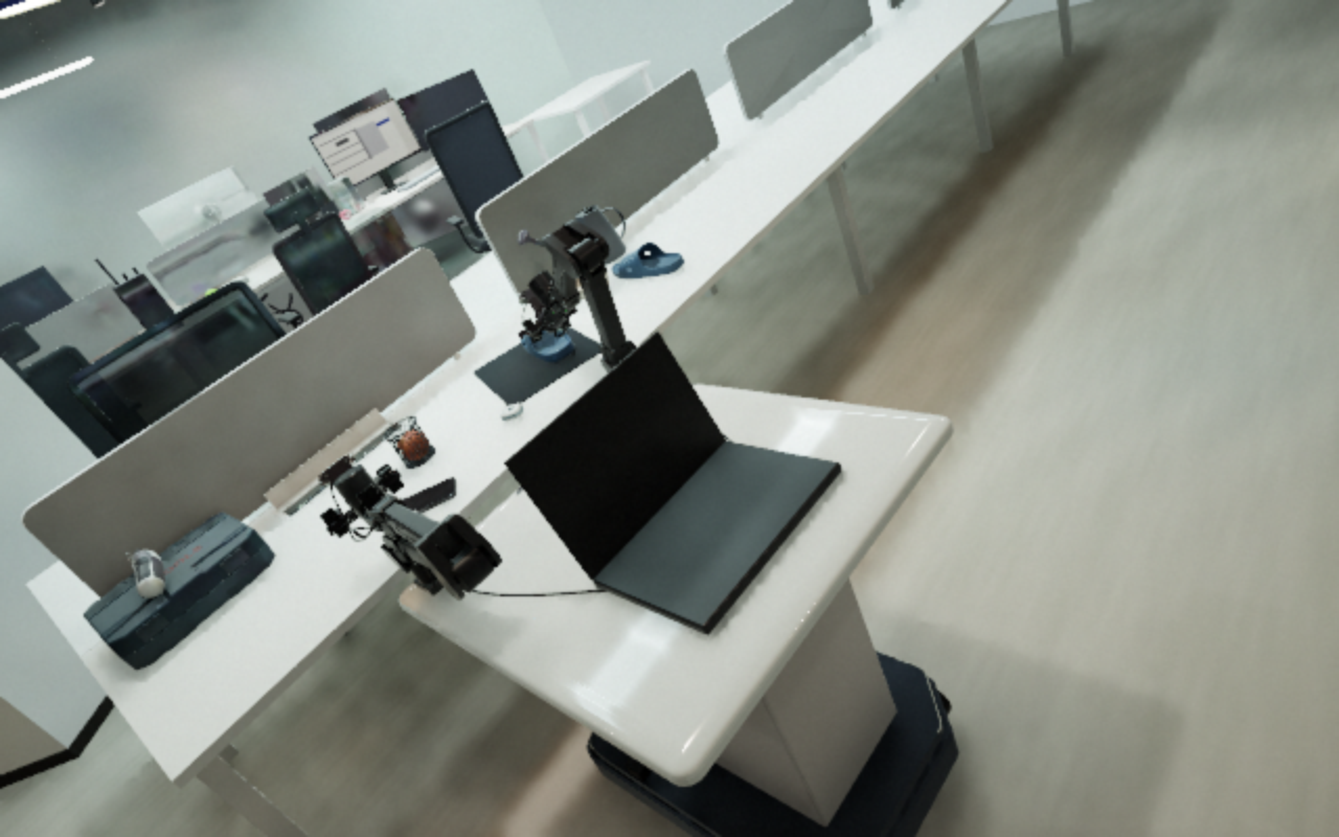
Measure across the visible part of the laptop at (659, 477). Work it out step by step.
True size: about 40.9 cm
Edge pixels: (570, 406), (766, 564)
Apparent size = sqrt((766 - 570)^2 + (564 - 406)^2) = 252 px
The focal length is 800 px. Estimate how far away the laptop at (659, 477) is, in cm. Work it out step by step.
Depth = focal length * true size / apparent size = 800 * 40.9 / 252 = 129.8 cm
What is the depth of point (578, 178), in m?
2.74
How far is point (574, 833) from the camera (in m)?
1.84
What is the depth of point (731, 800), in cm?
160.4
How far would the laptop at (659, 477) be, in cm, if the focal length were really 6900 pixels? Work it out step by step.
Depth = focal length * true size / apparent size = 6900 * 40.9 / 252 = 1119.9 cm
